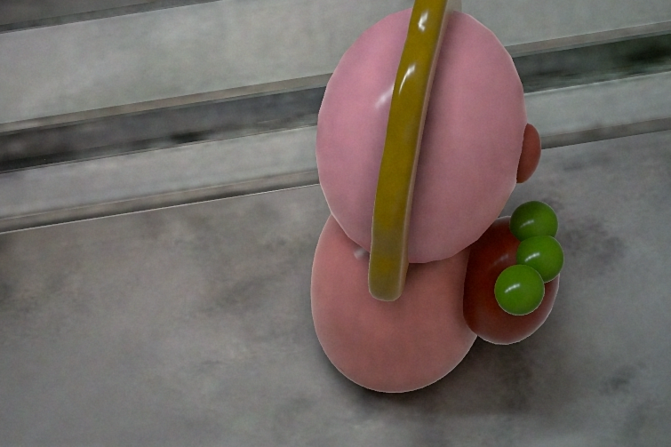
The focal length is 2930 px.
length of the small pink toy	6.1 cm
true width of the small pink toy	3.5 cm
the small pink toy z distance from camera	45.7 cm
